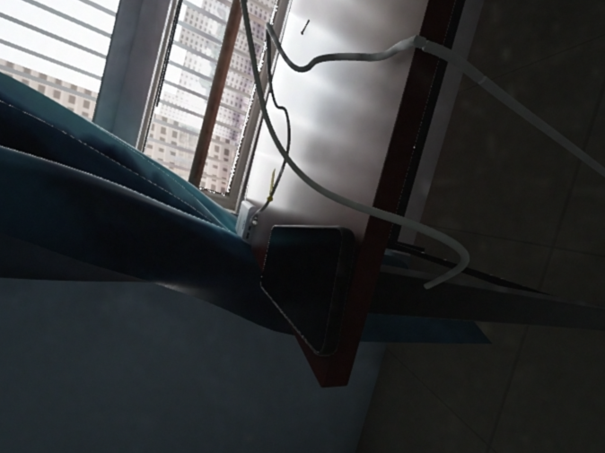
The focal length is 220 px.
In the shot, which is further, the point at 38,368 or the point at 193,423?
the point at 193,423

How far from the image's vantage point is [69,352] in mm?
605

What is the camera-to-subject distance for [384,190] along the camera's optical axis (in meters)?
0.127

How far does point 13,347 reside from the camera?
22.19 inches

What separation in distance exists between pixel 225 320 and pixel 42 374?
46.7 cm

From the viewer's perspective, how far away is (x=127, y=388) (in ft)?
2.195

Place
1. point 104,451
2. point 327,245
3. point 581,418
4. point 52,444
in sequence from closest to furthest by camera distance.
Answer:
1. point 327,245
2. point 581,418
3. point 52,444
4. point 104,451

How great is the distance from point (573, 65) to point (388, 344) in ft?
3.619

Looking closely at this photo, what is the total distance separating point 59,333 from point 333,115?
0.866 meters

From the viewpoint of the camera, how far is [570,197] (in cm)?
57.0

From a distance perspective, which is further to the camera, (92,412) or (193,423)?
(193,423)

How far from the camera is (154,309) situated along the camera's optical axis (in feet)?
2.159

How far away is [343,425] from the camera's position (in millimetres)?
985

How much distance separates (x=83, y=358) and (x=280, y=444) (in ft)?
2.497

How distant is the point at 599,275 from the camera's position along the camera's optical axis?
50.9 cm

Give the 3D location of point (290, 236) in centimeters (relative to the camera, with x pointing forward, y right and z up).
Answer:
(21.0, -1.1, -0.9)

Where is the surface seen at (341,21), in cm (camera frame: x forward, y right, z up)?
(23.2, 4.2, 22.0)
